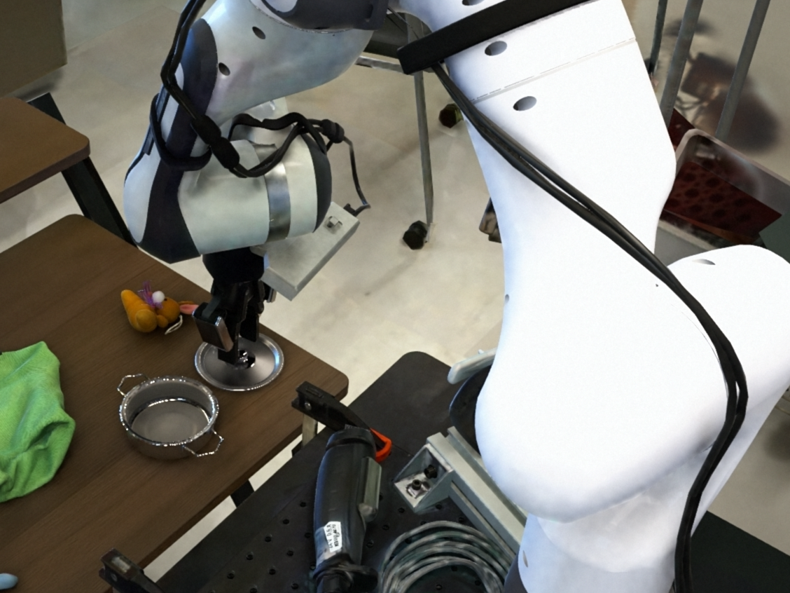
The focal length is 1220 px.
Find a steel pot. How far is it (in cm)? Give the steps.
Pixel: (174, 431)
Endpoints: (121, 419), (218, 411)
Apparent size = sqrt((218 - 121)**2 + (419 - 411)**2) = 97 px
Actual size ~ 9.8 cm
Depth = focal length * actual size / apparent size = 1220 * 9.8 / 97 = 123.3 cm
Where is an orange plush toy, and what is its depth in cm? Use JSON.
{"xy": [144, 310], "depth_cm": 135.8}
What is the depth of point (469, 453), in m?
1.144
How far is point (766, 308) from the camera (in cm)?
73.7
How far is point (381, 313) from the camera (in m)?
2.526
